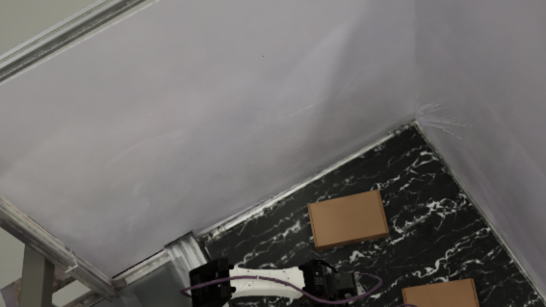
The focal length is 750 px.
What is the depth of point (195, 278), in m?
1.69
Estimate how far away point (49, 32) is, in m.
1.35
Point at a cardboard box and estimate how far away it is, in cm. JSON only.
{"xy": [365, 212], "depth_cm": 208.1}
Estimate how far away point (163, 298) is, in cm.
213.0
